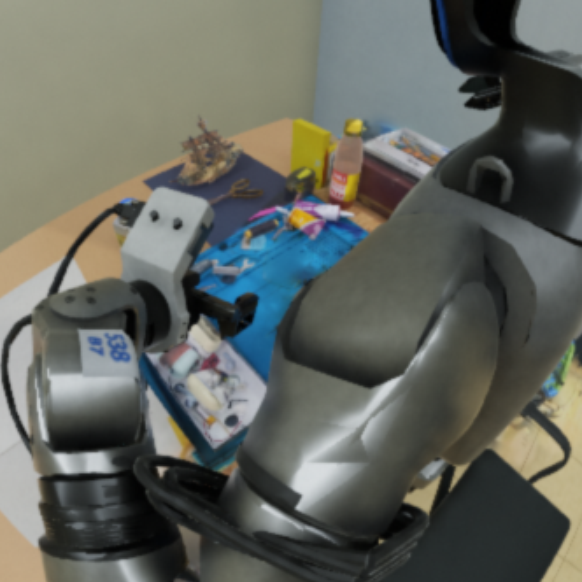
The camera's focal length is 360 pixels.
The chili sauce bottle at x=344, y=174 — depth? The chili sauce bottle at x=344, y=174 is at a depth of 23.9 inches.
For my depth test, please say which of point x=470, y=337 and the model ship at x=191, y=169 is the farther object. Of the pair point x=470, y=337 and the model ship at x=191, y=169, the one farther out is the model ship at x=191, y=169.
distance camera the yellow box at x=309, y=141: The yellow box at x=309, y=141 is at a depth of 25.5 inches.
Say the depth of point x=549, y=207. The depth of point x=549, y=207 is 4.9 inches.
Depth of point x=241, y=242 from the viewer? The distance between the camera and point x=241, y=242 comes out to 23.3 inches.
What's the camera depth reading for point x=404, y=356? Point x=404, y=356 appears at a camera distance of 4.1 inches.
